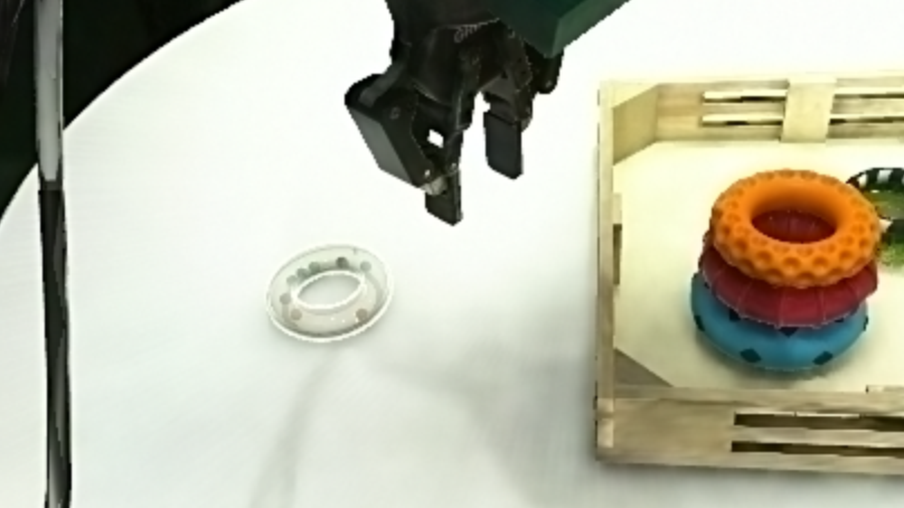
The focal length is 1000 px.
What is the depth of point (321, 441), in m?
0.573
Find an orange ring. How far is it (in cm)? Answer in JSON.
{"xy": [813, 189], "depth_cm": 56.0}
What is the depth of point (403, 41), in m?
0.448
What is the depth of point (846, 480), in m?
0.509
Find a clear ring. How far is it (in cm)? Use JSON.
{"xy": [309, 262], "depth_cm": 66.4}
